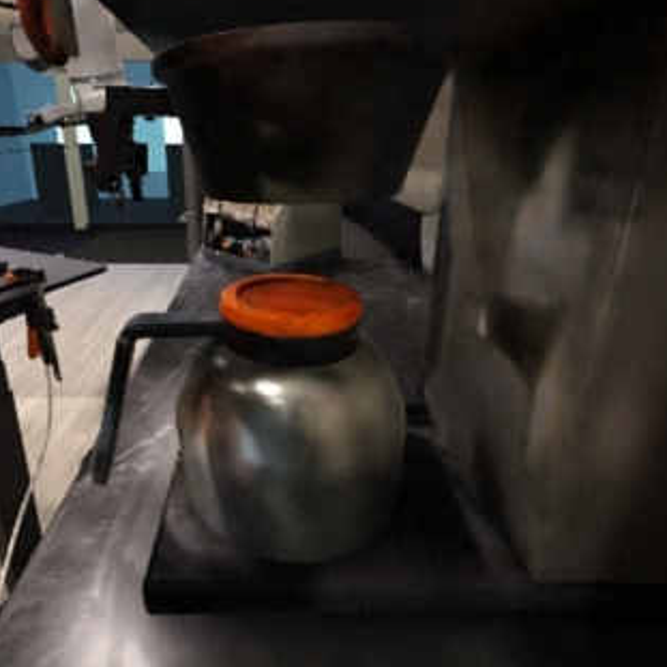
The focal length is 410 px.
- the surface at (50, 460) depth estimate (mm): 1431
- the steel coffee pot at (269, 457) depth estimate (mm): 246
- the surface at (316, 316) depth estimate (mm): 252
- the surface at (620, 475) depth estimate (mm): 280
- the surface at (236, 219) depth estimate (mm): 897
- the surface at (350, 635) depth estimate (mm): 286
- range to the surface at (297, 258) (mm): 912
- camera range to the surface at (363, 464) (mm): 267
